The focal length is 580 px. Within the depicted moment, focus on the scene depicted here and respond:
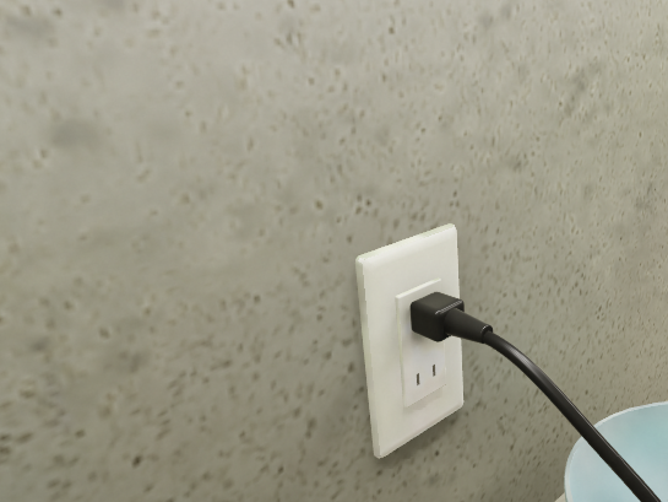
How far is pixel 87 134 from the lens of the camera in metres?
0.200

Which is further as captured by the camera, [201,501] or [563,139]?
[563,139]

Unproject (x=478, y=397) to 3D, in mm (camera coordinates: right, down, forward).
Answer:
(93, 93, 372)

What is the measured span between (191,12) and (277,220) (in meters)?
0.088

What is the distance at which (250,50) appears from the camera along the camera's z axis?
231mm

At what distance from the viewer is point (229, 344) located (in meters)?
0.250

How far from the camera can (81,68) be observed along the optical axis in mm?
195

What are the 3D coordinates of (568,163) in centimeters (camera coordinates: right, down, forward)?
(15.7, -5.8, 38.7)

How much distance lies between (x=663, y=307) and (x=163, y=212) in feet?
1.588

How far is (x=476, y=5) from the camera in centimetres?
30.5

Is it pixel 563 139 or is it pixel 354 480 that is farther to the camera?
pixel 563 139

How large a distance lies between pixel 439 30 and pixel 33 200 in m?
0.204

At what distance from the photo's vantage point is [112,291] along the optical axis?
21.5 centimetres

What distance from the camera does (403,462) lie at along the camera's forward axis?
0.337m

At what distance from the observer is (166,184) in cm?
22.0

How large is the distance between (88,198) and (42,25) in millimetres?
56

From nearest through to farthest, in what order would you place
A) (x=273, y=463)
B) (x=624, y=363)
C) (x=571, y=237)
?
(x=273, y=463) → (x=571, y=237) → (x=624, y=363)
